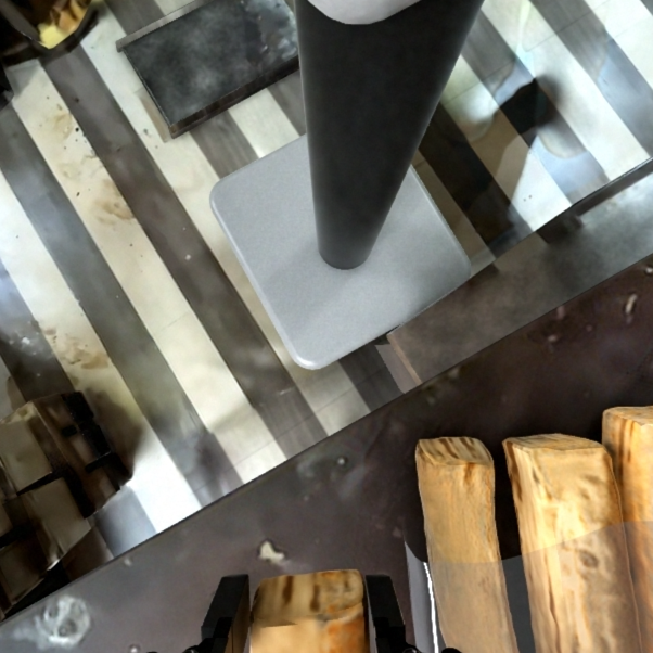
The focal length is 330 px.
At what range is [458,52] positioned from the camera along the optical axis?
23.0cm

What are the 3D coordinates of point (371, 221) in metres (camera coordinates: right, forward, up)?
(0.066, 0.487, 0.157)

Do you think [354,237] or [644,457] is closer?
[644,457]

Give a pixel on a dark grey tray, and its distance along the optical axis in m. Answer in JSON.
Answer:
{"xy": [193, 65], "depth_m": 1.065}

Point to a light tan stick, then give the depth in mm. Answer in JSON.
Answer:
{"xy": [470, 501], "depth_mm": 151}

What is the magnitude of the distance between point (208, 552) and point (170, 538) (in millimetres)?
22

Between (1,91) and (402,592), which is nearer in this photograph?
(402,592)

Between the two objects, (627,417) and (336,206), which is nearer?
(627,417)

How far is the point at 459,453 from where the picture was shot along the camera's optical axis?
0.16 m

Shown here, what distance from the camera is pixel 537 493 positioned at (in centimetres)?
15.8

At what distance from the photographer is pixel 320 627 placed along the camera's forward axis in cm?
9.7

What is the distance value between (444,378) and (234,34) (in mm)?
1386

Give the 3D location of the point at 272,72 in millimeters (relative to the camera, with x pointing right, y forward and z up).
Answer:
(-173, 1034, 814)

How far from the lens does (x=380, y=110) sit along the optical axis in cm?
25.1

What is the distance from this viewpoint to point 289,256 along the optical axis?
766mm

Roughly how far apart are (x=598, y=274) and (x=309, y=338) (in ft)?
1.93

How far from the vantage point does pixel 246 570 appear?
178 millimetres

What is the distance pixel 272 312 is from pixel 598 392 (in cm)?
64.2

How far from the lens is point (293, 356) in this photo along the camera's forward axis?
75.7 cm
